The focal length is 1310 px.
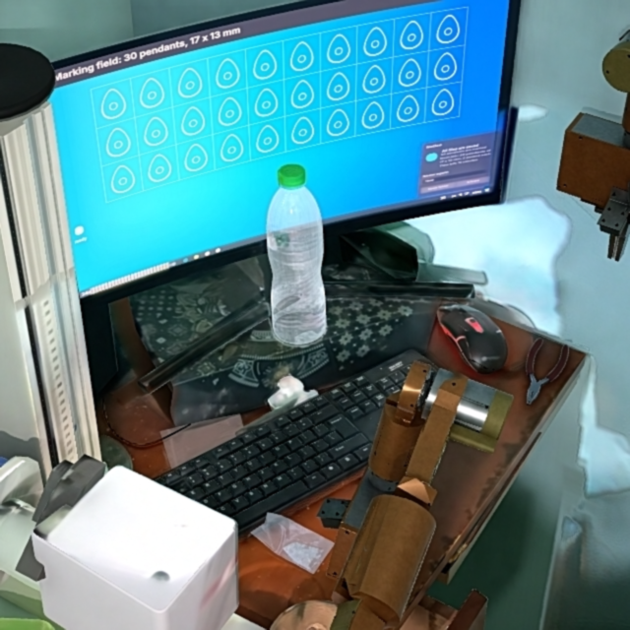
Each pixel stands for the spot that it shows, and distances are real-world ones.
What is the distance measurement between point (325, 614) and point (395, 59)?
0.61 metres

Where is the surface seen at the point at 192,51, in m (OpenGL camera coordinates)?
(-0.128, 0.274, -1.365)

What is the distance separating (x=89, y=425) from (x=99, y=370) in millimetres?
426

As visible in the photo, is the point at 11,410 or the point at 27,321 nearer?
the point at 27,321

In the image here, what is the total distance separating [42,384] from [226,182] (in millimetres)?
450

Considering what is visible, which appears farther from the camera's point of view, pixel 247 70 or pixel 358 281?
pixel 358 281

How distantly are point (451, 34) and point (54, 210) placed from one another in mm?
608

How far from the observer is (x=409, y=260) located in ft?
5.39

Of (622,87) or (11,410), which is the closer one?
(11,410)

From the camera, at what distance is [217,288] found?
5.515ft

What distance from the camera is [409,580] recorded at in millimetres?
1066

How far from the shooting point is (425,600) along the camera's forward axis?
4.812 ft

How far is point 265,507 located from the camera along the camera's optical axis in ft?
4.83

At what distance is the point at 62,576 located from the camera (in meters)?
1.00

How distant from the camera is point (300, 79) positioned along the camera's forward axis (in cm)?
144.4

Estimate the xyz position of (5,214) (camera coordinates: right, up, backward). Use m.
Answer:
(-0.234, 0.076, -0.990)

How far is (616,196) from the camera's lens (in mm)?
1467

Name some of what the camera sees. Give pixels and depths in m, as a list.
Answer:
- clear water bottle (303,316): 1.562 m
- red handled pliers (535,388): 1.636 m
